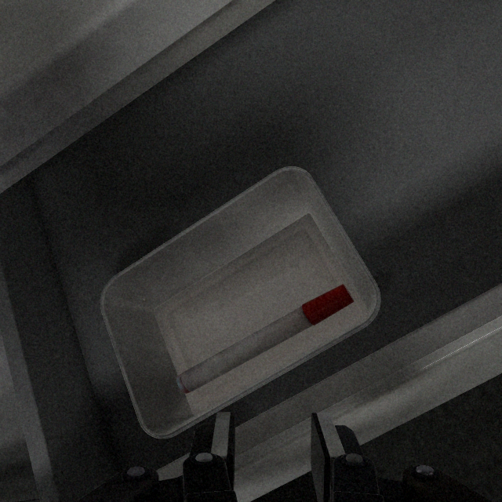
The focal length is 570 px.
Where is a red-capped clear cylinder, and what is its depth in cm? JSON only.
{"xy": [319, 313], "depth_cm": 36.6}
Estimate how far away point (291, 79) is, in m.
0.448
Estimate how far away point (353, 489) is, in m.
0.144
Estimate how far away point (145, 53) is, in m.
0.293
